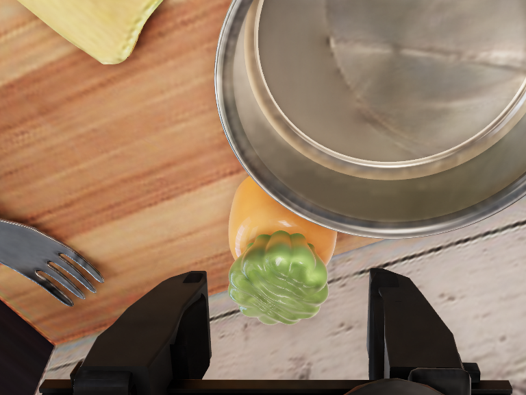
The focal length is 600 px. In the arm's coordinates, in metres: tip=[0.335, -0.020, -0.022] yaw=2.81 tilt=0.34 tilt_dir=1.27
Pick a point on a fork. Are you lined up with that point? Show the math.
Fork: at (24, 244)
Spot straight below the gripper: (291, 273)
Offset right in the image ≈ -0.103 m
Offset up in the image ≈ -0.027 m, ignoring height (the point only appears above the landing spot because of the viewpoint)
Image right, in the arm's axes = (cos(yaw), sin(yaw)) = (cos(2.81), sin(2.81)) = (-0.946, 0.326)
Image up, in the arm's axes = (-sin(yaw), cos(yaw)) = (-0.326, -0.946)
Move = offset right × image right + offset up × image up = -0.103 × (-0.946, 0.326) + (-0.027) × (-0.326, -0.946) = (0.106, -0.008) m
Goal = tip + move = (0.335, -0.020) + (0.106, -0.008) = (0.441, -0.028) m
Length of the move = √(0.106² + (-0.008)²) = 0.106 m
Lined up (within 0.02 m)? 0.106 ≥ 0.02, so no
